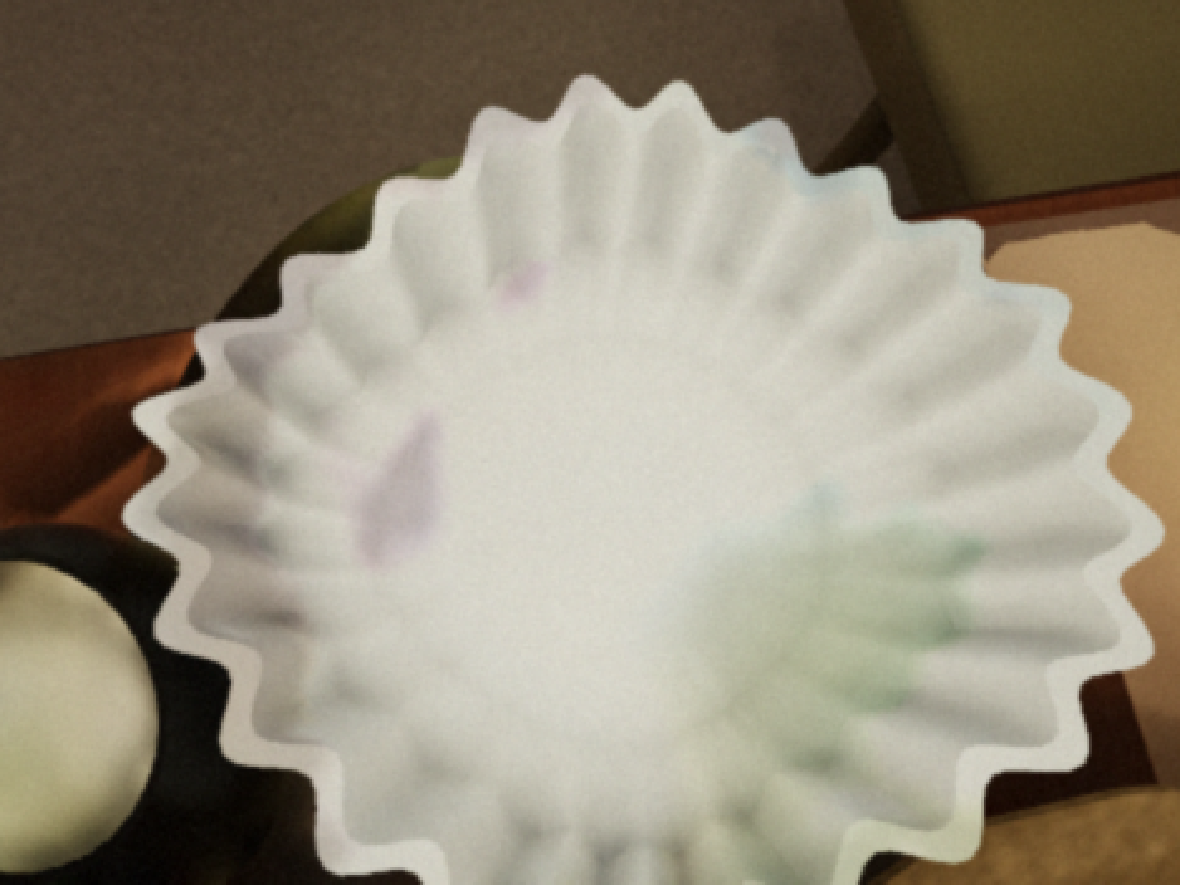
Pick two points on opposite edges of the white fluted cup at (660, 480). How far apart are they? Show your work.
Actual span ≈ 13.9 cm
Edge pixels: (153, 480), (1113, 480)
Apparent span = 1113 - 153 = 960 px
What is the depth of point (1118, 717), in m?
0.206
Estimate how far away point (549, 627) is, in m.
0.178
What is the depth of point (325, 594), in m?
0.174
